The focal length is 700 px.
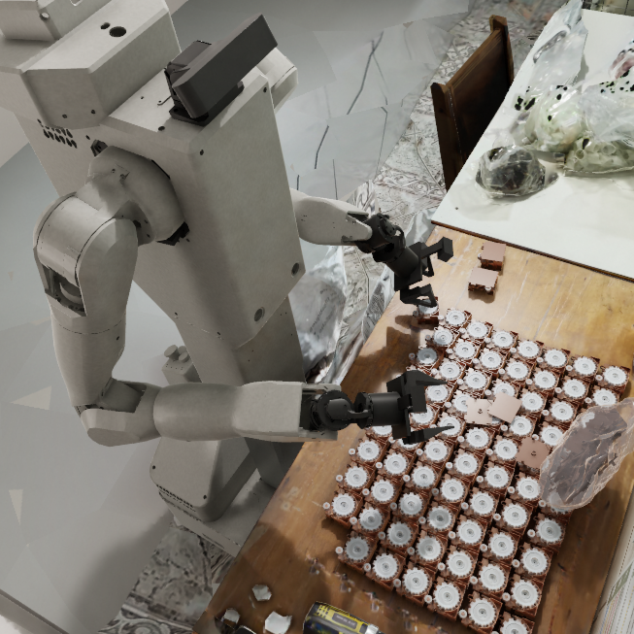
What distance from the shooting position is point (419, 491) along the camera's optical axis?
1.280m

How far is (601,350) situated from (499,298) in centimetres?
24.5

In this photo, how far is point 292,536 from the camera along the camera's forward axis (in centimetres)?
128.1

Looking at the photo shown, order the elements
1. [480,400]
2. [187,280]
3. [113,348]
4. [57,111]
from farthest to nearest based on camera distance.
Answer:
[480,400] > [187,280] > [113,348] > [57,111]

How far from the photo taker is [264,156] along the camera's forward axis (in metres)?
1.067

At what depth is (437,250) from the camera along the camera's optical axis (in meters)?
1.387

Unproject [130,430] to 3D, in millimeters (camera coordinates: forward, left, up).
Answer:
(1245, 332, -203)

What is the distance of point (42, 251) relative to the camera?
968 millimetres

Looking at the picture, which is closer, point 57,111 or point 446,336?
point 57,111

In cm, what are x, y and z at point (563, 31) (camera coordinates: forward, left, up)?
(204.0, -71.8, 83.0)

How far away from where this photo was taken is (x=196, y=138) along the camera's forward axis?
0.930 m

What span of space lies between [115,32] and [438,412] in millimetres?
898

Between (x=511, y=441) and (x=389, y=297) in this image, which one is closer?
(x=511, y=441)

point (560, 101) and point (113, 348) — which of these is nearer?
point (113, 348)

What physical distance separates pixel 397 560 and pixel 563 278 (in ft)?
2.499

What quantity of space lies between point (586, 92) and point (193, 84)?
1221 mm

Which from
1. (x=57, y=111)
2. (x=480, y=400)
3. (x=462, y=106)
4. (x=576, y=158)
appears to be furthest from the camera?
(x=462, y=106)

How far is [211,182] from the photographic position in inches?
38.45

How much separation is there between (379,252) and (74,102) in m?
0.669

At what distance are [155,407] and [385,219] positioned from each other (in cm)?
55.4

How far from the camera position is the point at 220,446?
1860 millimetres

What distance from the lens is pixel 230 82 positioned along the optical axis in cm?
88.4

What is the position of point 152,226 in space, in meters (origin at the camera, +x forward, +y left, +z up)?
(1.020, 0.238, 0.131)
